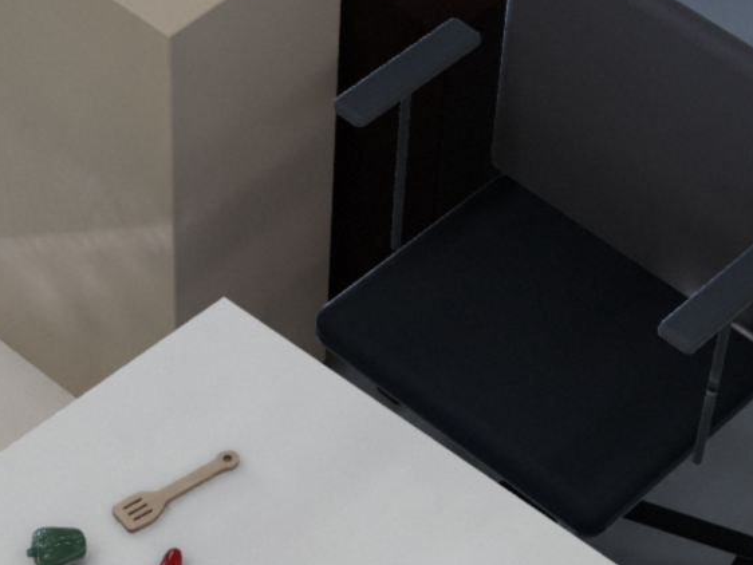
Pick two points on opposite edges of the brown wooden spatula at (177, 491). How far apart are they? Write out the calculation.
Real span ≈ 14.5 cm
Endpoints: (118, 521), (239, 460)
Apparent span = √((239 − 118)² + (521 − 460)²) = 136 px
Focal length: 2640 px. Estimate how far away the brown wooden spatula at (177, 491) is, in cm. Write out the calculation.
Depth = focal length × real span / apparent span = 2640 × 14.5 / 136 = 281.5 cm
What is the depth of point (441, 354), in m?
3.251
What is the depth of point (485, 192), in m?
3.444
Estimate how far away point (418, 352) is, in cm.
325.0
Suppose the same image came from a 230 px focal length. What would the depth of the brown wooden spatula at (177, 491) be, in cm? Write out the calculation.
Depth = focal length × real span / apparent span = 230 × 14.5 / 136 = 24.5 cm
